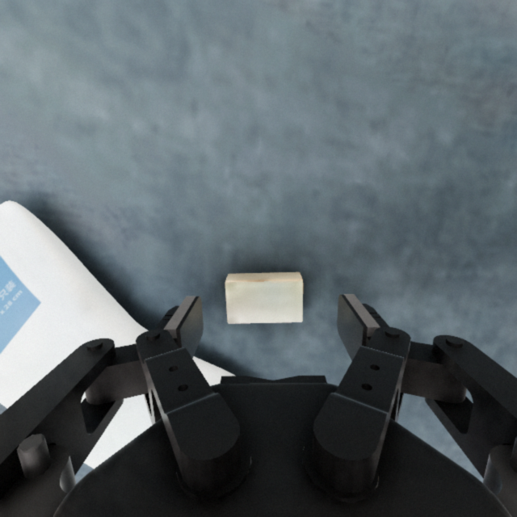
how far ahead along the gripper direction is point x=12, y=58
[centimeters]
1.9 cm forward.
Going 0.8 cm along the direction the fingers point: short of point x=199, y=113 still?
Yes.
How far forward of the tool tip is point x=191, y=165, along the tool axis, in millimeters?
Roughly 19 mm ahead of the tips.
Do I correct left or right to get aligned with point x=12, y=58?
My answer: left.
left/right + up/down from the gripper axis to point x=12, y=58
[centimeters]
In the end effector's frame, pointing the fingers straight at point x=12, y=58 calls for a shift of 12.6 cm to the left and 12.4 cm up.
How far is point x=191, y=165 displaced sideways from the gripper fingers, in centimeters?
4.1 cm to the left to line up with point x=191, y=165.
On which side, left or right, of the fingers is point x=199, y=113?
Left, I think.
